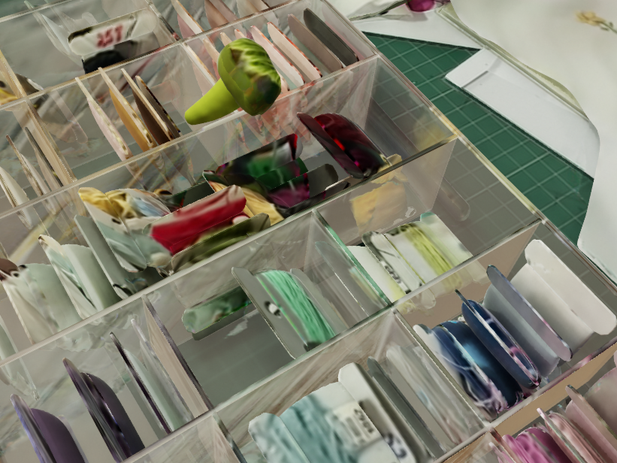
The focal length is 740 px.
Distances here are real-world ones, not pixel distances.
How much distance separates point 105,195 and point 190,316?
48mm

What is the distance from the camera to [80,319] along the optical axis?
0.232m

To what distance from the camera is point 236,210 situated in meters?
0.246

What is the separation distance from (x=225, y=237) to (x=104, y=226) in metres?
0.038

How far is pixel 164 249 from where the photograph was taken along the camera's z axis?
23.3 cm

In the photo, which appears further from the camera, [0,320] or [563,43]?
[563,43]

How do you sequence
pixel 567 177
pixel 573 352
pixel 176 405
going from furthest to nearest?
pixel 567 177
pixel 573 352
pixel 176 405

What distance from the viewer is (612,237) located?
0.294 metres

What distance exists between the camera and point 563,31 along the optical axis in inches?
14.11

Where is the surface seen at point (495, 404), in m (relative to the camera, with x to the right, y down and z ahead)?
(0.057, 0.053, 0.228)

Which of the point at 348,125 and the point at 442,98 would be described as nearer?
the point at 348,125

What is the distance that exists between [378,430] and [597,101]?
0.659ft

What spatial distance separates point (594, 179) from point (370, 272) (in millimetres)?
120

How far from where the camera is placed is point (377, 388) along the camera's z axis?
0.701 feet

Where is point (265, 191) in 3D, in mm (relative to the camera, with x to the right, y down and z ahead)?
(-15, -14, 265)

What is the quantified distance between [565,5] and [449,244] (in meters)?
0.165

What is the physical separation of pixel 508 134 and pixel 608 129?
42mm

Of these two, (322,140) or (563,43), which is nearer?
(322,140)

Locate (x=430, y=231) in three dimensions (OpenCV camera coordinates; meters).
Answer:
(0.046, 0.000, 0.281)

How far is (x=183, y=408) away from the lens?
0.671ft

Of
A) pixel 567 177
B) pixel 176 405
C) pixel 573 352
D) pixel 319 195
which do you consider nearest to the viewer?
pixel 176 405

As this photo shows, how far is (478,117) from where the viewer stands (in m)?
0.329

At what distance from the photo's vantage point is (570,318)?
0.239 metres
